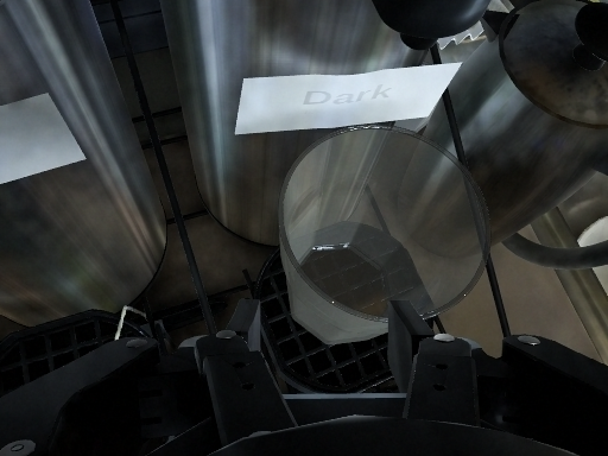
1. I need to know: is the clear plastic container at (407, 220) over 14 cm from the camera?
Yes.
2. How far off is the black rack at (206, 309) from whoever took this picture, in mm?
302 mm.
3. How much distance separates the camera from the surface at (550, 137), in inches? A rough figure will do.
11 in.
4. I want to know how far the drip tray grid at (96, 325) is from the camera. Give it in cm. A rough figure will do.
31 cm.
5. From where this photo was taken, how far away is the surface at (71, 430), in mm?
96 mm.
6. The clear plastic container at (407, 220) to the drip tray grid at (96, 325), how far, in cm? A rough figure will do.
19 cm.
